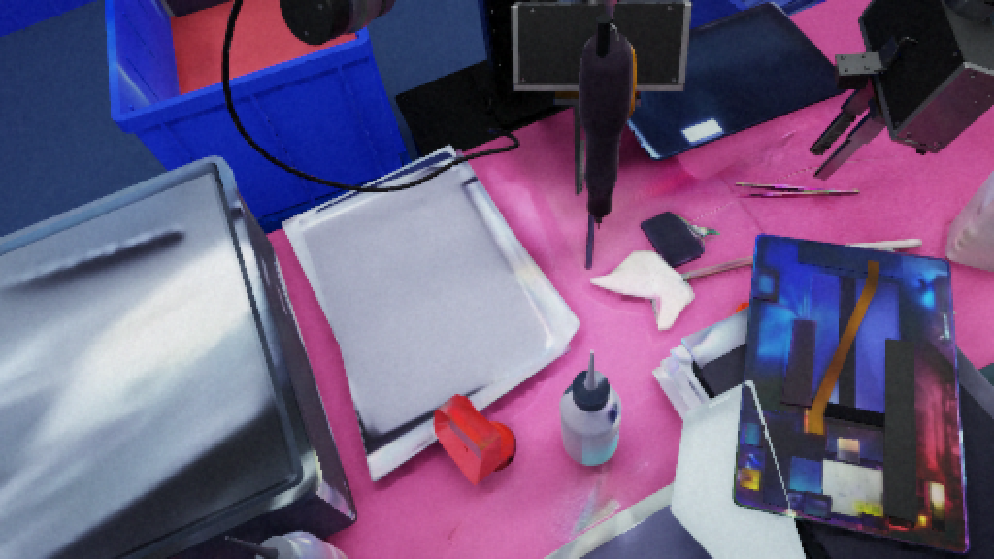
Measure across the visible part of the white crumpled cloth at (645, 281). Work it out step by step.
Physical size: about 7.8 cm
Edges: (619, 264), (683, 308)
Size in pixels = sqrt((683 - 619)^2 + (308 - 264)^2) = 78 px
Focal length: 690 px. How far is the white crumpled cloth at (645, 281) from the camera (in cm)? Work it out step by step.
Depth = focal length * physical size / size in pixels = 690 * 7.8 / 78 = 69.0 cm
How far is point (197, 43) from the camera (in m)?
1.467
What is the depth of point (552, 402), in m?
0.649
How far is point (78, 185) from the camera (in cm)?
188.7
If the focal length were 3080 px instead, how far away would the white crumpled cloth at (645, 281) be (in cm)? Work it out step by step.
Depth = focal length * physical size / size in pixels = 3080 * 7.8 / 78 = 308.0 cm
